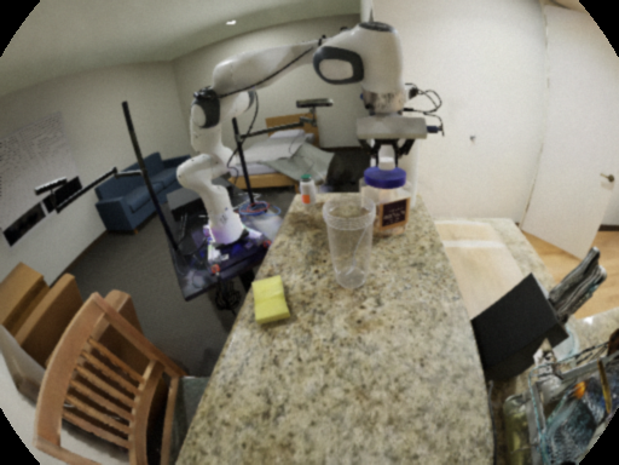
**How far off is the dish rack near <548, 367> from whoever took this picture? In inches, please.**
~9.9 in

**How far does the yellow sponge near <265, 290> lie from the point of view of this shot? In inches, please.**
~20.9 in

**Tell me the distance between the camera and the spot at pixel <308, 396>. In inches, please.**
~13.2 in

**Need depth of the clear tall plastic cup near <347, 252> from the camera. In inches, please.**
~18.0 in

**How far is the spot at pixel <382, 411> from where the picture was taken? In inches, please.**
~11.7 in

